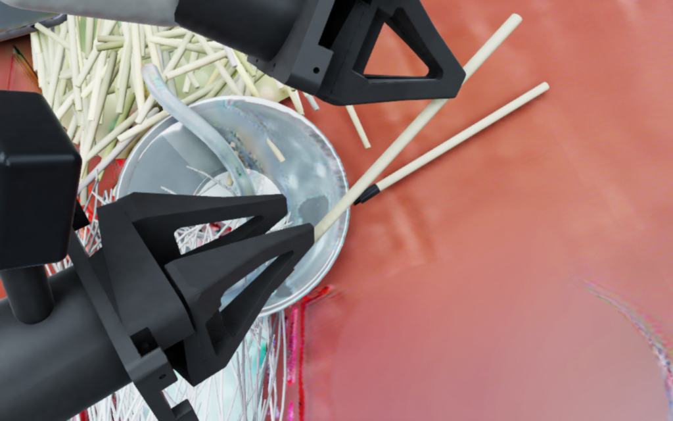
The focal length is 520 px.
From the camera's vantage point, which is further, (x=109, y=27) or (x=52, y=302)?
(x=109, y=27)

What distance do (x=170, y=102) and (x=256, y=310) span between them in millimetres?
201

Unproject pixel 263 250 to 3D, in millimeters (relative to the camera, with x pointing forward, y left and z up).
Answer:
(231, 32, -18)

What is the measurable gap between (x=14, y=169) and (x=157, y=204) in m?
0.094

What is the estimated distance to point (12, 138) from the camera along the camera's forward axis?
142 millimetres

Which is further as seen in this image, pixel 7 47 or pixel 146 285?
pixel 7 47

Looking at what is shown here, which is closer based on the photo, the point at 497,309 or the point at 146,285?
the point at 146,285

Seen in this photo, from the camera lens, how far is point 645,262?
16.96 inches

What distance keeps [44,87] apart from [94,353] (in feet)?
1.029

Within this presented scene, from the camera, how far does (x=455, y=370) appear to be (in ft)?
1.310

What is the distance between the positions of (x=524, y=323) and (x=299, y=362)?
18.1cm

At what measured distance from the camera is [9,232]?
0.148 metres

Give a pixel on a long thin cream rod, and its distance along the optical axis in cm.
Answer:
(346,202), 28.1 cm

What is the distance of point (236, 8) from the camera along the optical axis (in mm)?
210

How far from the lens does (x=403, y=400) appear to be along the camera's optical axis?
0.391m

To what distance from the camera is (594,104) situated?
1.524ft

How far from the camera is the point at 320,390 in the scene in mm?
390

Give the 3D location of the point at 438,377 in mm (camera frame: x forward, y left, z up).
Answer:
(397, -78, -128)
